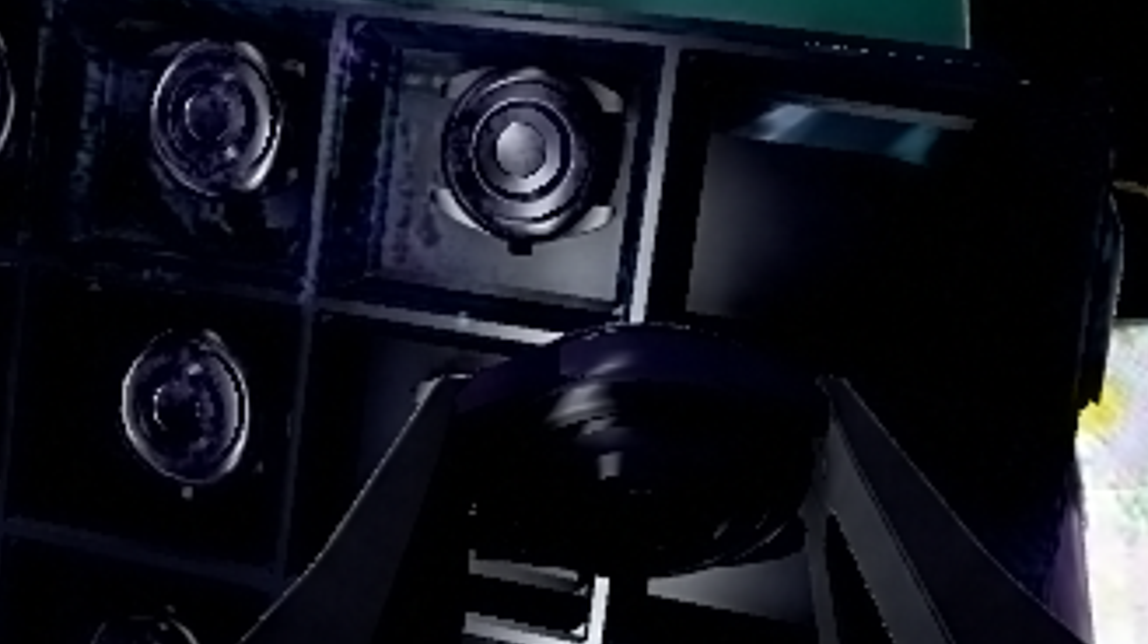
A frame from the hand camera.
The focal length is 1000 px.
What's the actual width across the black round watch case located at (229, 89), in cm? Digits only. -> 4.0
